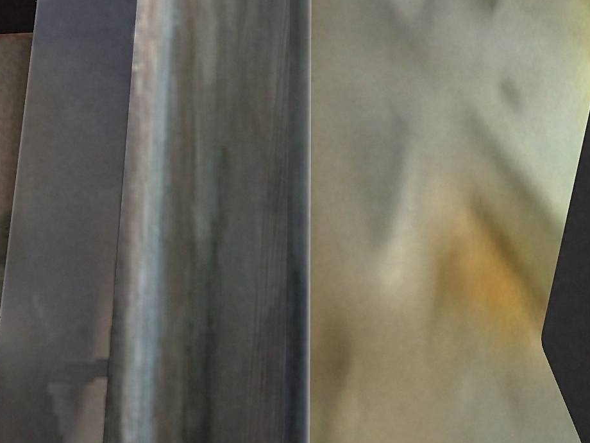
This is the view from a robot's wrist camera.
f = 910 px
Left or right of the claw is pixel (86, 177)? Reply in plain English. Relative to the gripper, pixel (86, 177) is on the left.
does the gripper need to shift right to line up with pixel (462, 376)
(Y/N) Y
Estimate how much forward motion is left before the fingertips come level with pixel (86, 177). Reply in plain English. In the gripper's forward direction, the gap from the tips to pixel (86, 177) measures 5.0 cm.
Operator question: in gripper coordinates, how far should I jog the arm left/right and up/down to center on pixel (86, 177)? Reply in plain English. Aligning the claw with pixel (86, 177) in the gripper's frame takes 2.4 cm left and 2.6 cm down.
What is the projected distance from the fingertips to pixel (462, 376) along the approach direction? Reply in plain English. The axial distance from the jaws to pixel (462, 376) is 13.3 cm.
